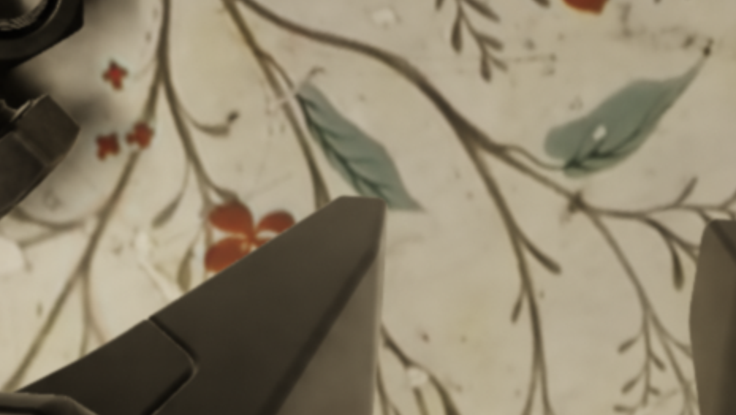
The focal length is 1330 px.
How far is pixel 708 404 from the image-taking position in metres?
0.104

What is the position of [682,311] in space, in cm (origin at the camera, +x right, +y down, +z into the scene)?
(5.8, 1.9, 24.1)

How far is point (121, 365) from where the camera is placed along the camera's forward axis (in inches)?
2.83

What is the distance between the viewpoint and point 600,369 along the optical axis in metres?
0.240

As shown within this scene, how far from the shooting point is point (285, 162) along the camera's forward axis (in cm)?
21.2

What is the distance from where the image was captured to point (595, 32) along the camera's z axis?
0.221 m

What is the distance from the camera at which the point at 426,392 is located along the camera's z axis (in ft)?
0.756

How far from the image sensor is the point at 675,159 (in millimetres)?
232

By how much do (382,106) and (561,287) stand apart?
48 mm

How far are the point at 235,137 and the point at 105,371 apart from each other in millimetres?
139

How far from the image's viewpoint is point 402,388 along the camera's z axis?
22.9 cm

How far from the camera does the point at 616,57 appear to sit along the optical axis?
22.3 centimetres

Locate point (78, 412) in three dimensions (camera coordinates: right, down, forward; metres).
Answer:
(-0.009, 0.006, 0.040)

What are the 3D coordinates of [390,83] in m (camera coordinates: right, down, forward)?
(0.004, -0.020, 0.213)
